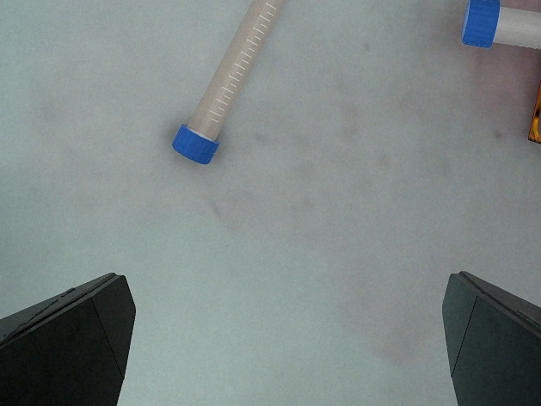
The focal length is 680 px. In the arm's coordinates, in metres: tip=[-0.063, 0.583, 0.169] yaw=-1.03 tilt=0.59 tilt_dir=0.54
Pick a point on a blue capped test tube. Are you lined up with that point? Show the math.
Blue capped test tube: at (518, 30)
Going straight down, the gripper lands at: (299, 132)
Error right in the image ~ 0.093 m
Error up in the image ~ 0.049 m
Image right, in the arm's axes = (cos(yaw), sin(yaw)) = (cos(-1.03), sin(-1.03)) = (0.515, -0.857)
Image up, in the arm's axes = (-sin(yaw), cos(yaw)) = (0.857, 0.515)
Move = error right * image right + error up * image up = 0.093 * (0.515, -0.857) + 0.049 * (0.857, 0.515) = (0.090, -0.054) m
Goal = tip + move = (-0.063, 0.583) + (0.090, -0.054) = (0.027, 0.529) m
Length of the move = sqrt(0.090**2 + (-0.054)**2) = 0.105 m
Lined up (within 0.02 m)? 0.105 >= 0.02, so no
